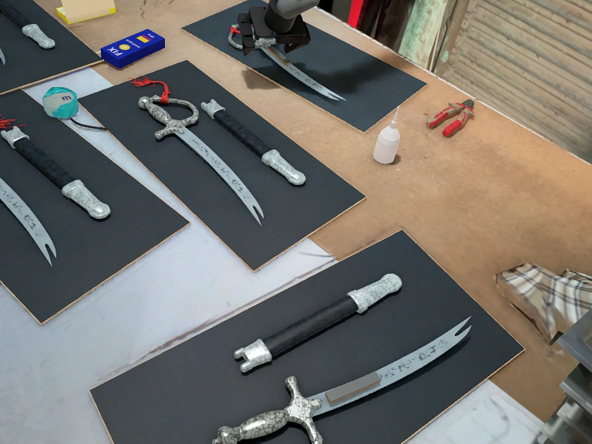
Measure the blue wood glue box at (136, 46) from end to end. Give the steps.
Actual size ≈ 13.7 cm
Endpoints: (105, 60), (161, 36)
Size in pixels = sqrt((161 - 105)^2 + (60 - 36)^2) = 61 px
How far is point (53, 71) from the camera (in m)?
1.05
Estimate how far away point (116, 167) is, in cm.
89.5
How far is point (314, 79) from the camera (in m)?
1.14
